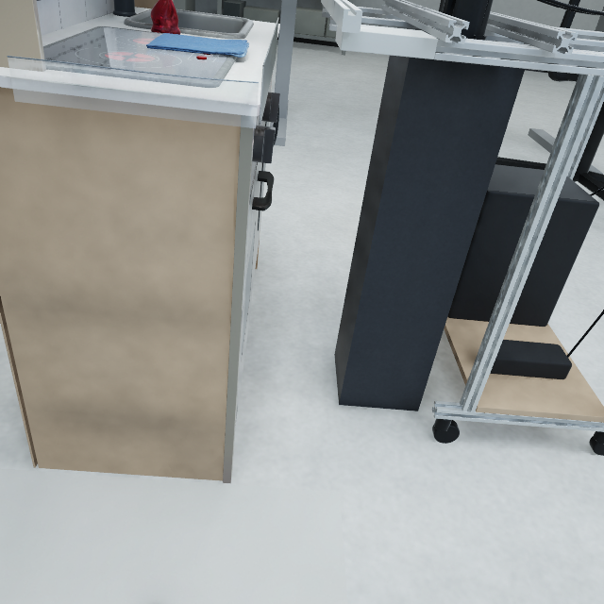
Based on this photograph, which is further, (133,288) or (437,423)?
(437,423)

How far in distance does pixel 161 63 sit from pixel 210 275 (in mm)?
227

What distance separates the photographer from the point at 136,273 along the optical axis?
594mm

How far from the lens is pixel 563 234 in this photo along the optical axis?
952 mm

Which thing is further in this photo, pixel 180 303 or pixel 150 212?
pixel 180 303

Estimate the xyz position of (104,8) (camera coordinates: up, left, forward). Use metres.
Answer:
(0.465, 0.313, 0.857)

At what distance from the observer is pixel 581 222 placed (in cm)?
93.9

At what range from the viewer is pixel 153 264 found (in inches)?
23.15

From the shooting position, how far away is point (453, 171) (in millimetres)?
713

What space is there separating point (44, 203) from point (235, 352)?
26.2 cm

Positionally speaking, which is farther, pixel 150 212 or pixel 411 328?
pixel 411 328

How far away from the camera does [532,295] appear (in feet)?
3.347

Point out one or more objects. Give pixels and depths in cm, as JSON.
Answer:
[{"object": "blue cloth", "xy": [207, 45], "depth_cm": 67.1}]

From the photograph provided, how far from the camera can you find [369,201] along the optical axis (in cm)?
81.9

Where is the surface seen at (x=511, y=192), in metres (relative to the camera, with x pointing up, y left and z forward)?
(0.184, -0.354, 0.914)

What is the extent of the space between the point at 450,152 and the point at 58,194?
47.1cm

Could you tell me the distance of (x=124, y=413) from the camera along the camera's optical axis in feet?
2.321

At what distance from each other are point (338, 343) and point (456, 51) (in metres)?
0.567
